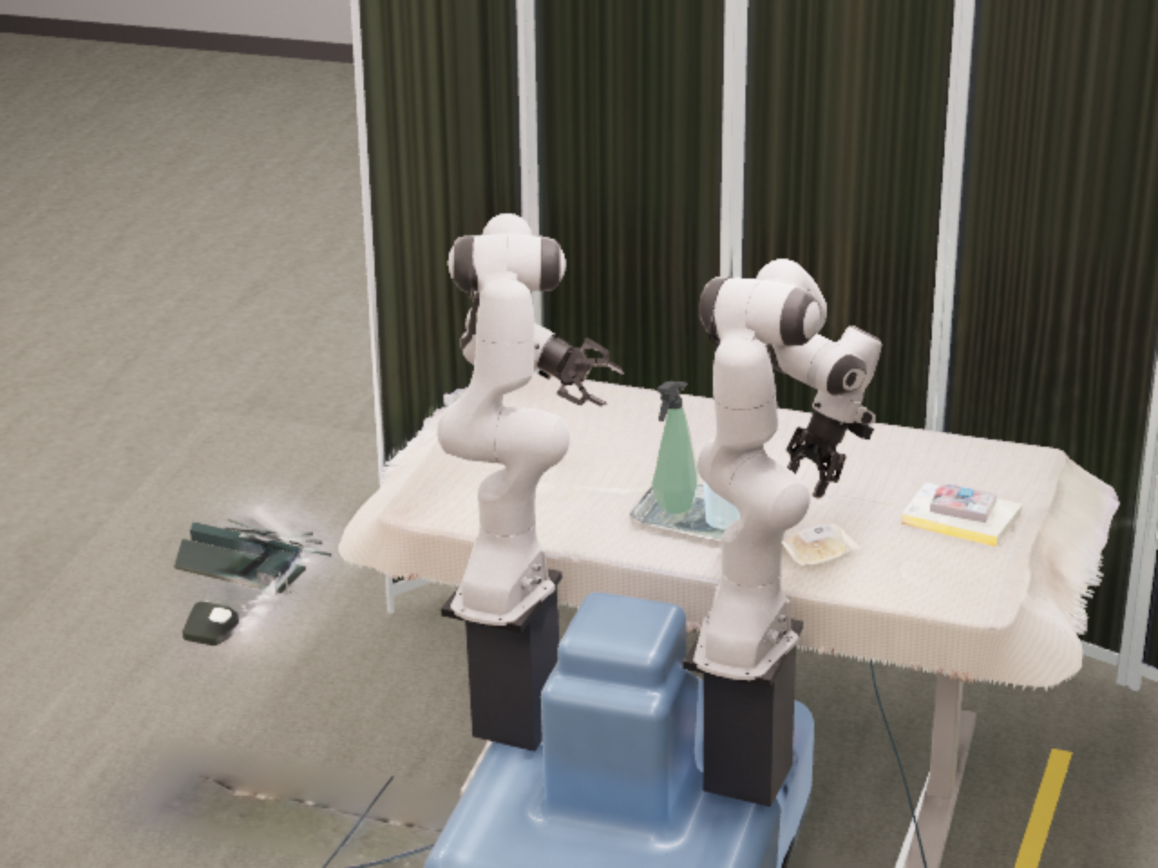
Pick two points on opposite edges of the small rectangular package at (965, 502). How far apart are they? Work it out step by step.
Actual size ~ 12.3 cm
Endpoints: (933, 496), (993, 508)
Apparent size = sqrt((993 - 933)**2 + (508 - 496)**2) = 61 px
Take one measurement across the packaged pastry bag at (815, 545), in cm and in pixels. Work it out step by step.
Actual size ~ 12.1 cm
Endpoints: (790, 556), (844, 533)
Apparent size = sqrt((844 - 790)**2 + (556 - 533)**2) = 59 px
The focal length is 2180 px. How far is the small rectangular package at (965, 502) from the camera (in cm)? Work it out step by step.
Distance = focal length * actual size / apparent size = 2180 * 12.3 / 61 = 439.6 cm
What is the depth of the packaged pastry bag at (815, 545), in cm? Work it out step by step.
Distance = focal length * actual size / apparent size = 2180 * 12.1 / 59 = 447.1 cm
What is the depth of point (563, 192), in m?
5.21
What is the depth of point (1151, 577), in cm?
502.4
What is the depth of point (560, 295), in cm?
535.3
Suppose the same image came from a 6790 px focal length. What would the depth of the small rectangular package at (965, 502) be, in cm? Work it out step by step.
Distance = focal length * actual size / apparent size = 6790 * 12.3 / 61 = 1369.1 cm
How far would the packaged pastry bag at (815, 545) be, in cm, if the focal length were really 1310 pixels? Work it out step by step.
Distance = focal length * actual size / apparent size = 1310 * 12.1 / 59 = 268.7 cm
